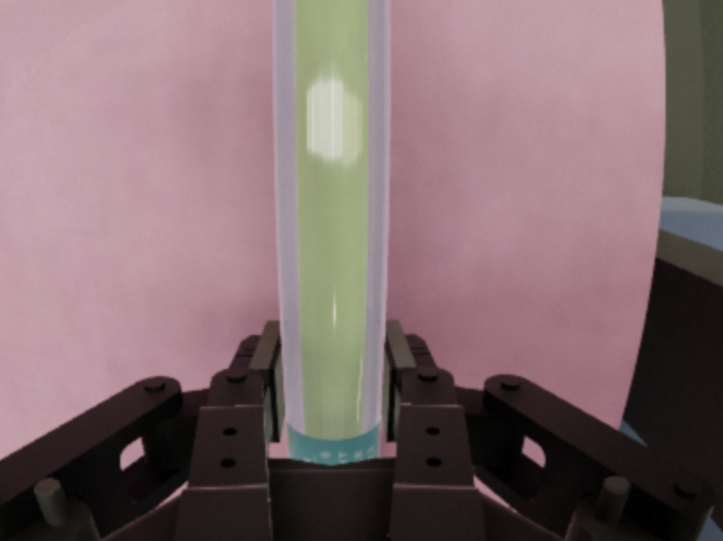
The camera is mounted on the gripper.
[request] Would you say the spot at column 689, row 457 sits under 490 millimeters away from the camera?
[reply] Yes
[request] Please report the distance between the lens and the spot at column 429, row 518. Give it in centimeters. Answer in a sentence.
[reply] Seen from the camera, the spot at column 429, row 518 lies at a depth of 5.7 centimeters.
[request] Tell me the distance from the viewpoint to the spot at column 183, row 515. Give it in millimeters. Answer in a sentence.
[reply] The spot at column 183, row 515 appears at a camera distance of 55 millimeters.
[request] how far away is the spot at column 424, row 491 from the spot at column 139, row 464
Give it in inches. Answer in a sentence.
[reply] The estimated distance from the spot at column 424, row 491 to the spot at column 139, row 464 is 3.0 inches.
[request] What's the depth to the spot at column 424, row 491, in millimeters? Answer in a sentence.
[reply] Looking through the camera, the spot at column 424, row 491 is about 63 millimeters away.
